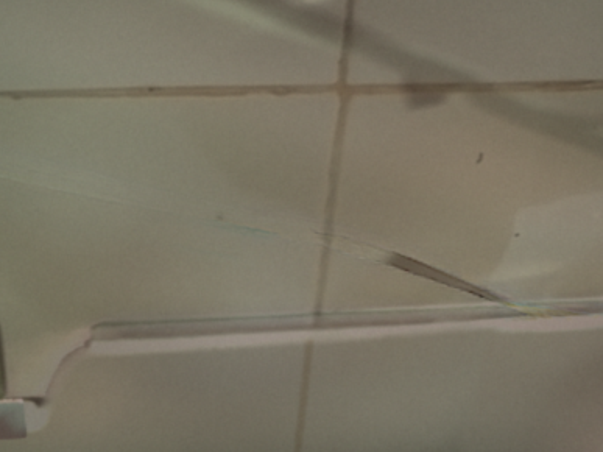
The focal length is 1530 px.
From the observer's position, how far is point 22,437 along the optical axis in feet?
2.080

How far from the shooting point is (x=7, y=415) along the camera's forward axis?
2.037 ft

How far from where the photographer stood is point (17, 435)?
0.632 metres

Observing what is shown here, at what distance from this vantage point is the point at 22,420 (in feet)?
2.050
